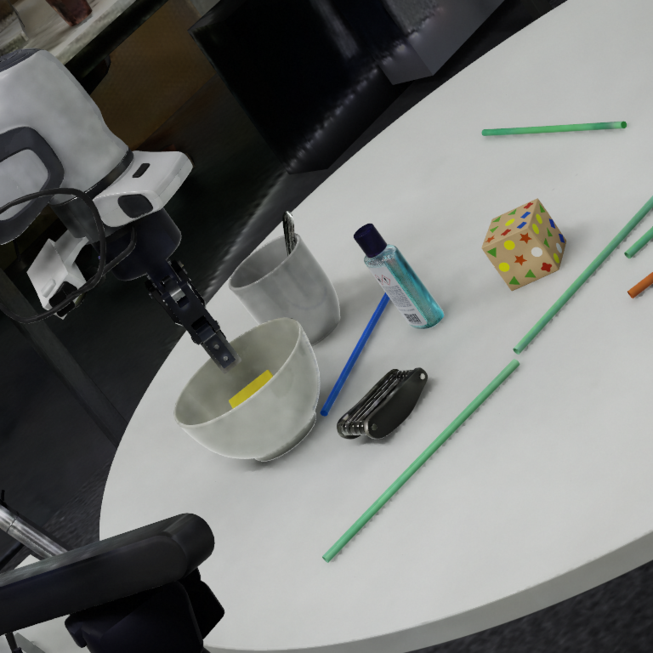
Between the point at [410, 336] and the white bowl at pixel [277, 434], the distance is 0.18 meters.
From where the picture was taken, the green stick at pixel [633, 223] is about 1.92 meters away.
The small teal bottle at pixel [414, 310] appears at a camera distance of 2.01 meters.
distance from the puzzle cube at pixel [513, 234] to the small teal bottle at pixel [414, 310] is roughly 0.13 meters
